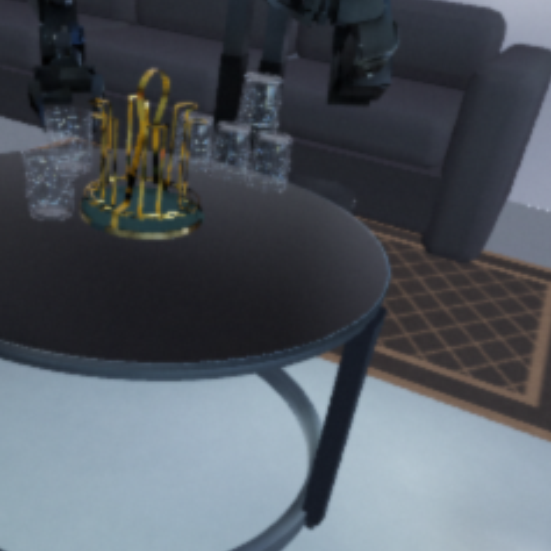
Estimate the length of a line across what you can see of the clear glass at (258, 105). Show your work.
Physical size ≈ 10.6 cm
Edge pixels: (255, 135), (262, 72)
Size in the image = √((262 − 255)² + (135 − 72)²) = 63 px
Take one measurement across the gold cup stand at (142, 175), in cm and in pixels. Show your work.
Physical size ≈ 23.5 cm
Edge pixels: (141, 239), (145, 72)
Size in the image = √((145 − 141)² + (239 − 72)²) = 167 px
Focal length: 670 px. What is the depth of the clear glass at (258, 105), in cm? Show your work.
Distance from the camera = focal length × physical size / size in the image = 670 × 10.6 / 63 = 112.7 cm
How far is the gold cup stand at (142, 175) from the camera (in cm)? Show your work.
Distance from the camera = focal length × physical size / size in the image = 670 × 23.5 / 167 = 94.3 cm
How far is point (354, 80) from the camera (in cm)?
128.9
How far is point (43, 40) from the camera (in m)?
1.116
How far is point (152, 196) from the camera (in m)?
1.150
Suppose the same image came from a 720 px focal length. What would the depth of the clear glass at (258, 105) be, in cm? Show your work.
Distance from the camera = focal length × physical size / size in the image = 720 × 10.6 / 63 = 121.1 cm
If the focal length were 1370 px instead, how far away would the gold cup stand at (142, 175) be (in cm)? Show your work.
Distance from the camera = focal length × physical size / size in the image = 1370 × 23.5 / 167 = 192.8 cm
